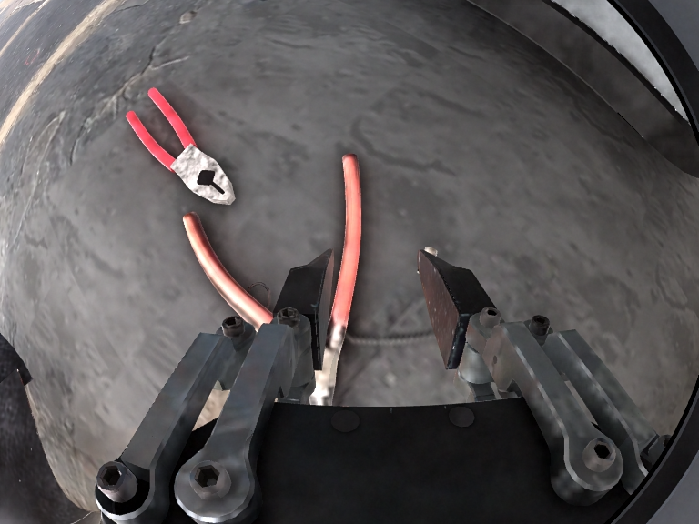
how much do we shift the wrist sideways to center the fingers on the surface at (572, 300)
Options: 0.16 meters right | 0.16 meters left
0.16 meters right

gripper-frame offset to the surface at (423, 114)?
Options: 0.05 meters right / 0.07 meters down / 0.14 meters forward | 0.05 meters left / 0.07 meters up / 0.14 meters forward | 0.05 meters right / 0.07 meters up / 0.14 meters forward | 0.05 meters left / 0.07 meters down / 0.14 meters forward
0.05 meters right / 0.07 meters up / 0.14 meters forward

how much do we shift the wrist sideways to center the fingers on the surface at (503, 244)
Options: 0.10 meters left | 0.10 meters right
0.10 meters right

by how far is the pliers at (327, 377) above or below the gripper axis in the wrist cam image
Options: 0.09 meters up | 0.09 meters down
0.09 meters down

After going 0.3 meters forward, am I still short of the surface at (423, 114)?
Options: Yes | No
No

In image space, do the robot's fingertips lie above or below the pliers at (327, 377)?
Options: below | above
above

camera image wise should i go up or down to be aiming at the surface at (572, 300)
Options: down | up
down

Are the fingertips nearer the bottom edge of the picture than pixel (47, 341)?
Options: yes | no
no

